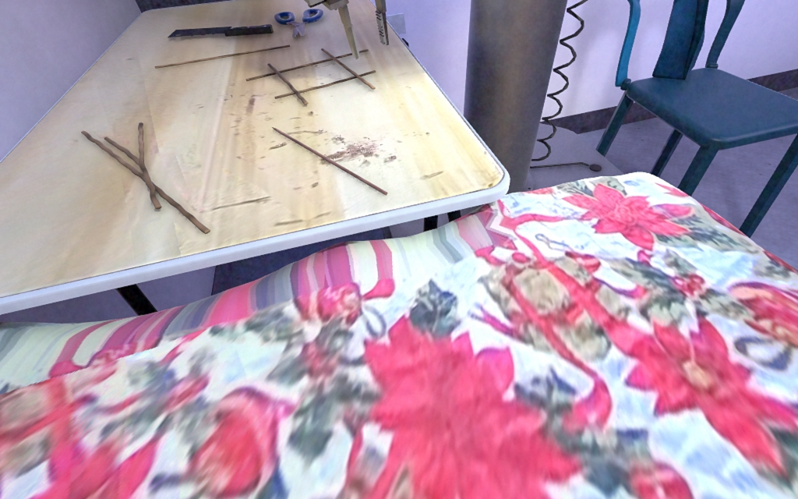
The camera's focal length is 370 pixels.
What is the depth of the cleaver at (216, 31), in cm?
83.0
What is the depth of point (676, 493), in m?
0.23
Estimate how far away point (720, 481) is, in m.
0.23
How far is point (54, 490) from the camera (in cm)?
25.2
